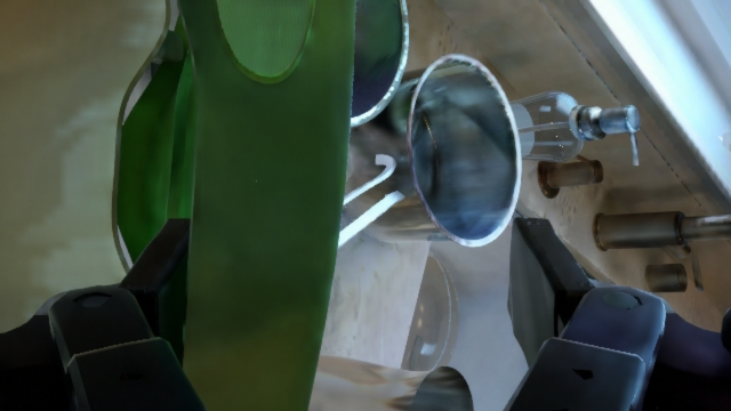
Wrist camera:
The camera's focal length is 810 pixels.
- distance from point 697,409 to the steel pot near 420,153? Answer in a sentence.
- It's about 72.5 cm.
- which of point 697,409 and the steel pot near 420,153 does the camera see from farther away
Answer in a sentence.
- The steel pot near 420,153 is further.
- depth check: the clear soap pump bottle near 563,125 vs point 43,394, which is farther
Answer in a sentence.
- The clear soap pump bottle near 563,125, it's more distant.
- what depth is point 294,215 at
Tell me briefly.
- Depth: 13.9 cm.
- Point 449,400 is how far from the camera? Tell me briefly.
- Maybe 61.3 cm.
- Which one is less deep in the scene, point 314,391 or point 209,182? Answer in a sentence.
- Point 209,182 is the nearer one.
